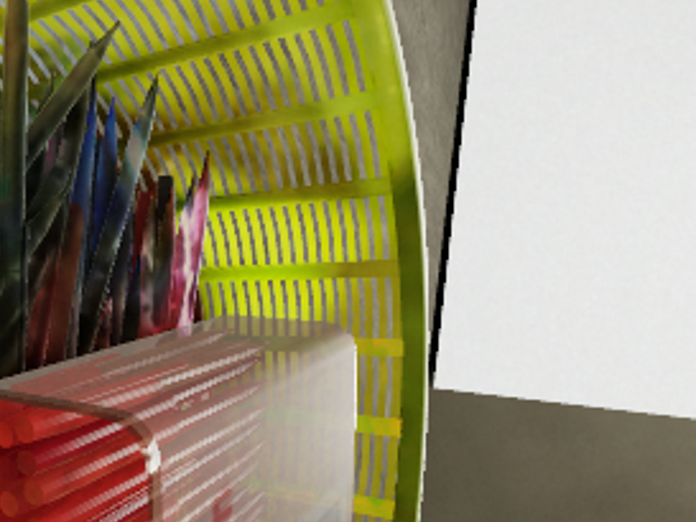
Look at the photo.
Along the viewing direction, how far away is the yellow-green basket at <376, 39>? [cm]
Depth: 25.5 cm.
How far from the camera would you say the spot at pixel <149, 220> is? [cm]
Somewhere near 27.5 cm.
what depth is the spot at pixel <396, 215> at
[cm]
The camera is 30.3 cm from the spot at pixel <396, 215>.
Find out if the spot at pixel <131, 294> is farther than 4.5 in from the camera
Yes.
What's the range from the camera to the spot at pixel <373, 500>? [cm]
The depth is 32.3 cm.
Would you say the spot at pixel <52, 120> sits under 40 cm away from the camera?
Yes.
